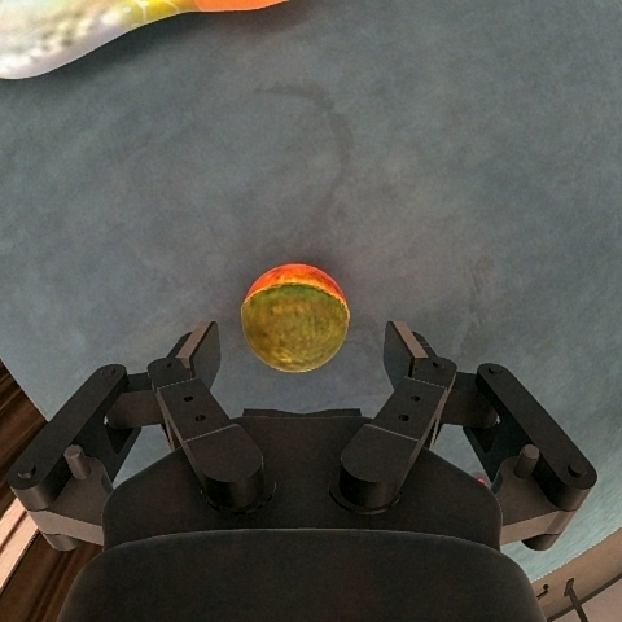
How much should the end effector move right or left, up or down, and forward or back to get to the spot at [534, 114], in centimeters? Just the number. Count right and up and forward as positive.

+12.9, +11.8, +3.3

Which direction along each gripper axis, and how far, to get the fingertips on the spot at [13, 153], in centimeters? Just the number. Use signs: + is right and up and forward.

-17.4, +10.3, +3.0

